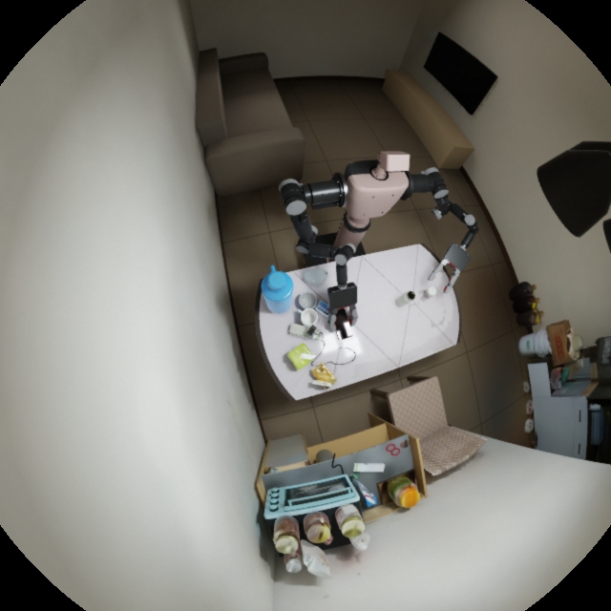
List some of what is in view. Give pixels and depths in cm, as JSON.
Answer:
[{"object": "large blue vacuum flask", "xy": [282, 302], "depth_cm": 117.4}]

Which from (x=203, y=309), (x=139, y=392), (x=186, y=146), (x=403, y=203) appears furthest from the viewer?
(x=403, y=203)

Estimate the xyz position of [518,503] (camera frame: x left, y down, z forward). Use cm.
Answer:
(-100.7, 93.4, 66.0)

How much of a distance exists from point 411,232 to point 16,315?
2.82m

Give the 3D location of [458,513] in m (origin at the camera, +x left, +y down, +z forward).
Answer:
(-0.764, 1.036, 0.835)

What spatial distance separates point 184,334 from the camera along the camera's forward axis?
2.836ft

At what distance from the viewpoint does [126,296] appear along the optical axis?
1.678ft

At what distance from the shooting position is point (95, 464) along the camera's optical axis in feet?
0.84

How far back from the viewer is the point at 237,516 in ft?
2.38

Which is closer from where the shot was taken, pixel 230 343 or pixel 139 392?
pixel 139 392

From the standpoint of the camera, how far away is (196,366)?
0.90m

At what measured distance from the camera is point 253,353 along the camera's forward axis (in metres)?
2.08

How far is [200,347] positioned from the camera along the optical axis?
40.20 inches

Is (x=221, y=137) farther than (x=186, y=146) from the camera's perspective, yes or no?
Yes

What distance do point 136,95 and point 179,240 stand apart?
0.64 metres

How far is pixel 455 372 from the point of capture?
2.16 metres

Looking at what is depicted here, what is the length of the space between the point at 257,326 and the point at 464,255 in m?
1.25

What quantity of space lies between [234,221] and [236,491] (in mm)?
2211
